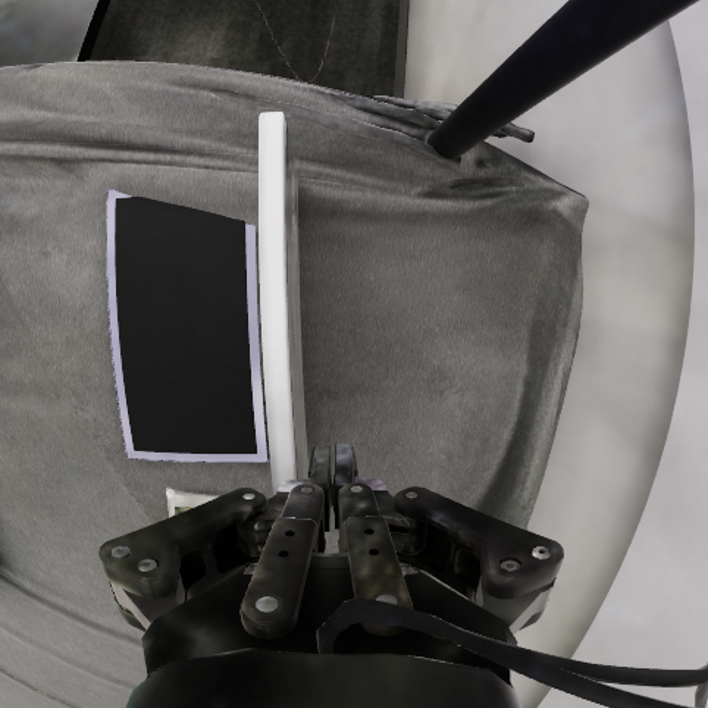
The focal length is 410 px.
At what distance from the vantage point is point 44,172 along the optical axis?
0.688ft

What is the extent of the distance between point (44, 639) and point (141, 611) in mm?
458

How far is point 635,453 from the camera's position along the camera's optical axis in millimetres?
217

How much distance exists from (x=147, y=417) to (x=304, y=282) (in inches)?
5.66

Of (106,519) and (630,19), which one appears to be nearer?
(630,19)

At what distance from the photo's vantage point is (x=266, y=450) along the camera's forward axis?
0.281 metres

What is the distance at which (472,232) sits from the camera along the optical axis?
0.868 ft

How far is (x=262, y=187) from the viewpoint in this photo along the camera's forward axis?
0.431ft

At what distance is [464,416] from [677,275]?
6.89 inches

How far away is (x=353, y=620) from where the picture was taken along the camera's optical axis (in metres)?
0.073

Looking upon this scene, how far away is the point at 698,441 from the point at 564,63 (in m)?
0.181

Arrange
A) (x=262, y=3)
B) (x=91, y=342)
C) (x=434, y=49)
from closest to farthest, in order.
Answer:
1. (x=91, y=342)
2. (x=434, y=49)
3. (x=262, y=3)

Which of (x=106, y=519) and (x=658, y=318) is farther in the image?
(x=106, y=519)

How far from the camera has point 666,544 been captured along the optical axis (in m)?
0.159

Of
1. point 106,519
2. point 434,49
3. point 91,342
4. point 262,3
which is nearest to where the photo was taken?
point 91,342

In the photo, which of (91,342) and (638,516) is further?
(91,342)

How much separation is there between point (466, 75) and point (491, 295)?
411mm

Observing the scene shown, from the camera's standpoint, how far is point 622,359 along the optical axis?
9.30 inches

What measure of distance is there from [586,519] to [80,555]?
409mm

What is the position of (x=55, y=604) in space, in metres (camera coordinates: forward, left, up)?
(0.287, 0.290, -0.271)

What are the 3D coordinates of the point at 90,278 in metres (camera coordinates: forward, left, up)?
(0.238, 0.181, 0.045)

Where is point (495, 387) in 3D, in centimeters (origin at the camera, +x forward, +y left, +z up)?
(29.2, -10.4, -2.7)

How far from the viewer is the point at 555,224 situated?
0.880ft
